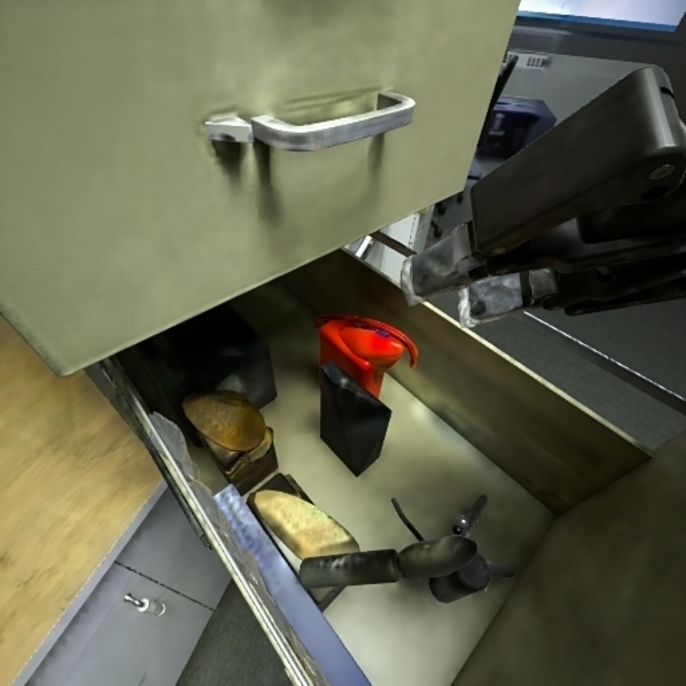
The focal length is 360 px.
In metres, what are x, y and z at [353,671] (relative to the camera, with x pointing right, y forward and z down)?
(0.006, 0.218, 0.202)

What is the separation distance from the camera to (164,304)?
193 millimetres

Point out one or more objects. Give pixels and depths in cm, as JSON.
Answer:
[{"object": "gray cabinet door", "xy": [140, 645], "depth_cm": 72.7}, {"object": "small black tripod", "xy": [469, 570], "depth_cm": 21.4}, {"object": "black angular container", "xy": [353, 406], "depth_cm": 39.4}]

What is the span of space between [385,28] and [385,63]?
1.5 centimetres

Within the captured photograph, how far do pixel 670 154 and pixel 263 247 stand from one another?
184mm

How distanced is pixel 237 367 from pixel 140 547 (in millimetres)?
443

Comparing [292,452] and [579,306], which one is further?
[292,452]

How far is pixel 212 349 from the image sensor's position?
0.44 metres

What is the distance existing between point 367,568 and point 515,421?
280mm

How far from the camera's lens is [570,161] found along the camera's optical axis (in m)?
0.10

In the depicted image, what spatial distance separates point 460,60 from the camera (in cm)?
24.0

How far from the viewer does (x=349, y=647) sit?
35.0 cm

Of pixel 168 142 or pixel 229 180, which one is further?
pixel 229 180

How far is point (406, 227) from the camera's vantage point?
1342mm

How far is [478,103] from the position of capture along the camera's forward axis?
281 mm

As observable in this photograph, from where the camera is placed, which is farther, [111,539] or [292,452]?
[111,539]

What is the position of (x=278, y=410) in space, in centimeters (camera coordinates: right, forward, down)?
(-9.6, 52.4, 10.0)

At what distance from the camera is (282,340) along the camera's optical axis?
2.022 feet
